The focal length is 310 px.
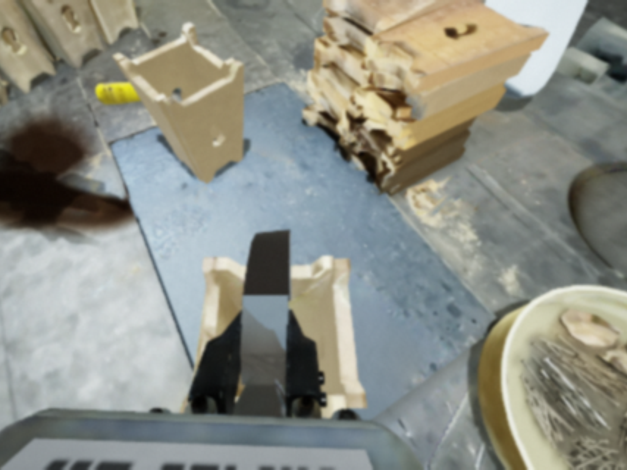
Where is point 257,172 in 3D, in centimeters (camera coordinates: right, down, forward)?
(-8.9, -9.8, 49.1)

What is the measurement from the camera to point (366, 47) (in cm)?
35.1

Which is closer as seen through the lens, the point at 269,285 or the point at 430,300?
the point at 269,285

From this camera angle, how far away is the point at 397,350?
0.37m

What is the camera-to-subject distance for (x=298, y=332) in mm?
139

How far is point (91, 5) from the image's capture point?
60.0cm

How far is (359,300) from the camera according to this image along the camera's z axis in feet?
1.31

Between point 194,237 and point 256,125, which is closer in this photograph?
point 194,237

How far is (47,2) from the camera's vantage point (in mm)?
525

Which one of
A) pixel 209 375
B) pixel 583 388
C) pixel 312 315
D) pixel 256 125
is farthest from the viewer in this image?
pixel 256 125

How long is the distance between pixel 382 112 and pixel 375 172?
0.11m

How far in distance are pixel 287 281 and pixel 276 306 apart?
0.054ft

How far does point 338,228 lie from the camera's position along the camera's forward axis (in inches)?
17.70

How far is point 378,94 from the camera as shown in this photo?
0.38m

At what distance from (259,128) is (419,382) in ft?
1.46

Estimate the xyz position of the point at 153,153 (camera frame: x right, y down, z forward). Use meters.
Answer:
(-0.263, -0.133, 0.498)

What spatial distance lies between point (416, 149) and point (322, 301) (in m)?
0.28
